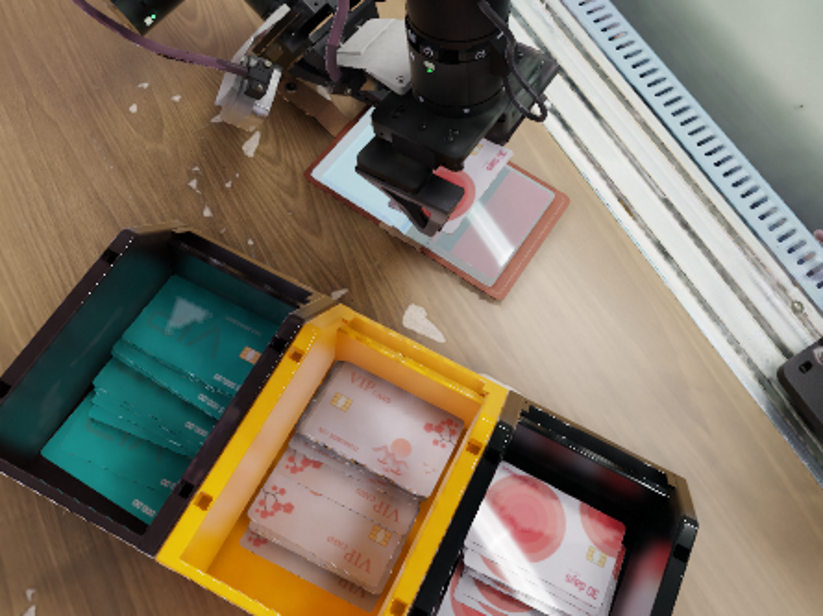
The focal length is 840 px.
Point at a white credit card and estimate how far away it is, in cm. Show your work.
Location: (357, 415)
Edges: (323, 396), (447, 459)
Size in the image = √((447 − 323)² + (459 − 396)²) = 139 px
True size ≈ 8.5 cm
Distance from the camera = focal length × true size / size in the image = 840 × 8.5 / 139 = 51.4 cm
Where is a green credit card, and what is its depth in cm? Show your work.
Location: (230, 332)
Edges: (181, 369), (219, 296)
Size in the image = √((219 − 181)² + (369 − 296)²) = 82 px
True size ≈ 5.4 cm
Distance from the camera = focal length × true size / size in the image = 840 × 5.4 / 82 = 55.3 cm
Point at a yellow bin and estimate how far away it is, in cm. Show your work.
Location: (282, 594)
Edges: (240, 424), (441, 536)
Size in the image = √((441 − 240)² + (536 − 424)²) = 230 px
True size ≈ 12.0 cm
Distance from the camera = focal length × true size / size in the image = 840 × 12.0 / 230 = 43.8 cm
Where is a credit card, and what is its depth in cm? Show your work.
Location: (577, 529)
Edges: (529, 573), (571, 495)
Size in the image = √((571 − 529)² + (573 − 495)²) = 89 px
True size ≈ 5.4 cm
Distance from the camera = focal length × true size / size in the image = 840 × 5.4 / 89 = 51.0 cm
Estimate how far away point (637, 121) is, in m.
0.692
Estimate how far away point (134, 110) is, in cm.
62.2
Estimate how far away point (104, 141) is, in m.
0.606
